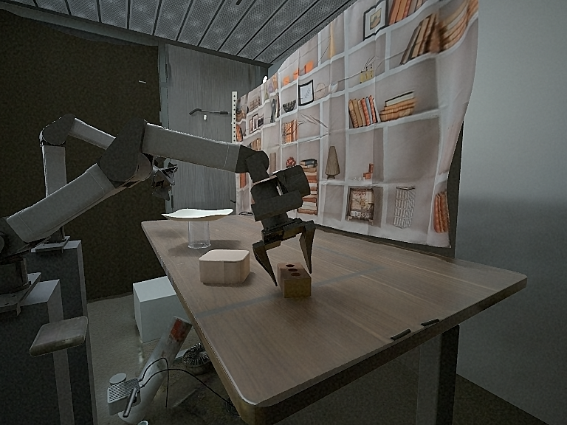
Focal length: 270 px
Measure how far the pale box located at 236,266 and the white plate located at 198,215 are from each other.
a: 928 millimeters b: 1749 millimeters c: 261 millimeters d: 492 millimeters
d: 492 millimeters
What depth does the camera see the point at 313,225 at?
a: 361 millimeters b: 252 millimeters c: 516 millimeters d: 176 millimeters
c: 516 millimeters
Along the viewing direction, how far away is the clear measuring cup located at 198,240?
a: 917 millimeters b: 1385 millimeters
a: 917 millimeters
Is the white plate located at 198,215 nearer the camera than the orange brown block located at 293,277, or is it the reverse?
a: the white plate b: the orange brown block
b: the orange brown block
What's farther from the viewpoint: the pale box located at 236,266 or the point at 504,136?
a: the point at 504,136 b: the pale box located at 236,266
a: the point at 504,136
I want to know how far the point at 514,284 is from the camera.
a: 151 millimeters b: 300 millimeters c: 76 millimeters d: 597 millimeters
d: 597 millimeters
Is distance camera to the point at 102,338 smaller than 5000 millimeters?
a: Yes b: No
a: Yes
